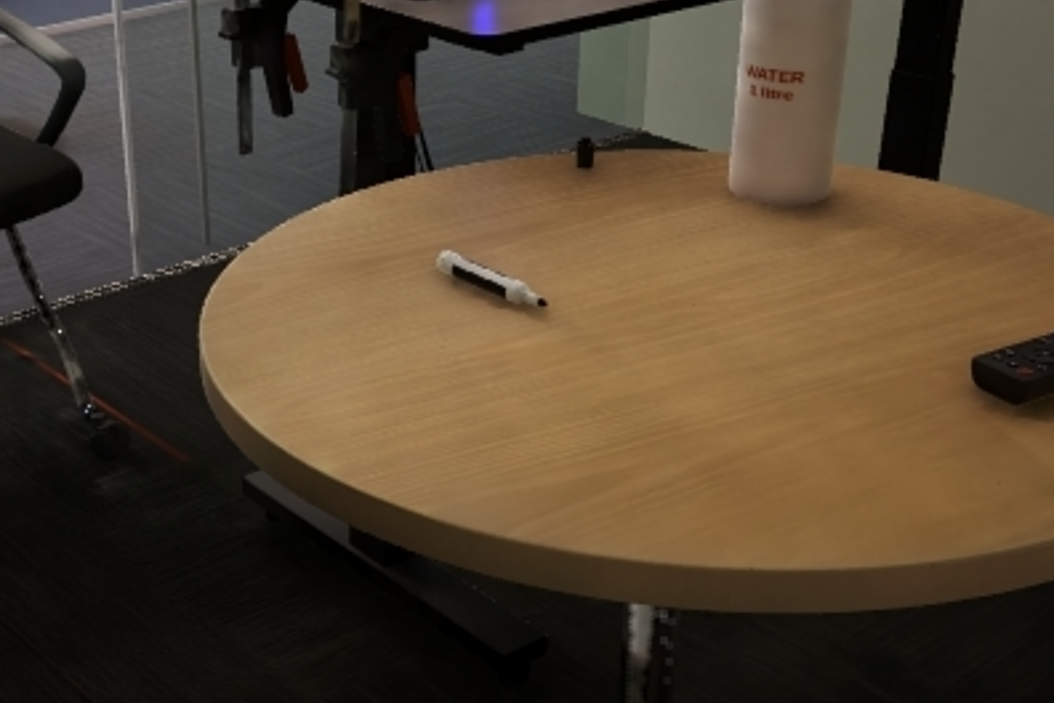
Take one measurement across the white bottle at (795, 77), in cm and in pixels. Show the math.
Real size ≈ 8.9 cm
Edge pixels: (737, 71), (843, 82)
Apparent size = sqrt((843 - 737)^2 + (82 - 71)^2) = 107 px
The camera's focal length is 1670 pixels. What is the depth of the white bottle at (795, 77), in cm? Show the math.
Depth = focal length * real size / apparent size = 1670 * 8.9 / 107 = 138.9 cm
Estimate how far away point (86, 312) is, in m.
3.07
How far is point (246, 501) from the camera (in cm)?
242.3
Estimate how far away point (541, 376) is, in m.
1.19
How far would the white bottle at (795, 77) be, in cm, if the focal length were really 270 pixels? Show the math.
Depth = focal length * real size / apparent size = 270 * 8.9 / 107 = 22.5 cm
